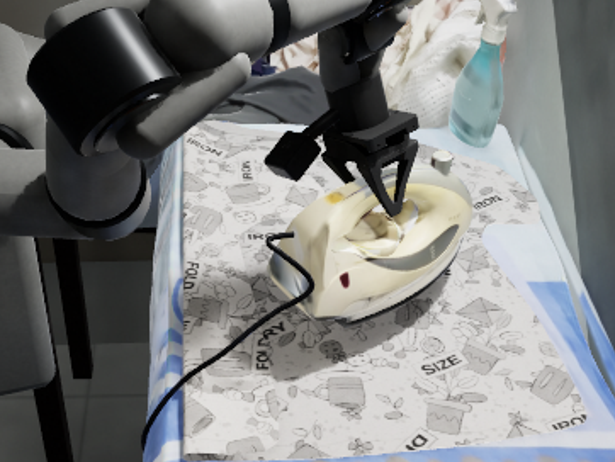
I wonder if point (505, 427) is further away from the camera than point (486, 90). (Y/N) N
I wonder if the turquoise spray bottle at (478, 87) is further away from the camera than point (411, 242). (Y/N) Y
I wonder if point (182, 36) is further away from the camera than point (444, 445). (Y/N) N
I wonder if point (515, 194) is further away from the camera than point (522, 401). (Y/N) Y
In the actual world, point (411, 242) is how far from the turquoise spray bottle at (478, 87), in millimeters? My estimate is 413 mm.
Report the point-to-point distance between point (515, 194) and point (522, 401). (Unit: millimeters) It comes to 391 mm.
